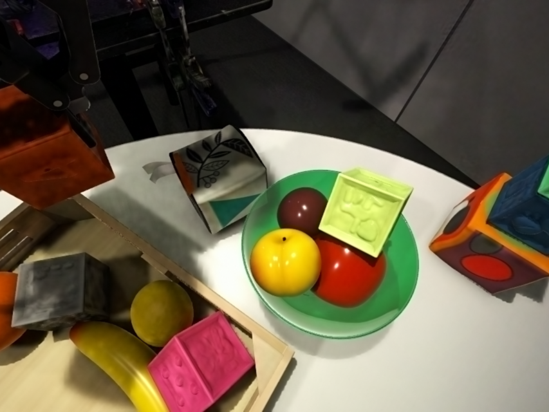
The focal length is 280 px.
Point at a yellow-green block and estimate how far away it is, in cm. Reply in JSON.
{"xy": [370, 211], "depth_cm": 22.4}
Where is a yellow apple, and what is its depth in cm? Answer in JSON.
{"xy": [286, 255], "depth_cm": 22.1}
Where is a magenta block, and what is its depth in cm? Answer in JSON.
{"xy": [184, 368], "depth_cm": 21.3}
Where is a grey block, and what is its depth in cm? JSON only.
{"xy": [76, 275], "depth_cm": 25.1}
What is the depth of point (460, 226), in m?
0.288
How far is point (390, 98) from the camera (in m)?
1.345
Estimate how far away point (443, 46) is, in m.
1.050
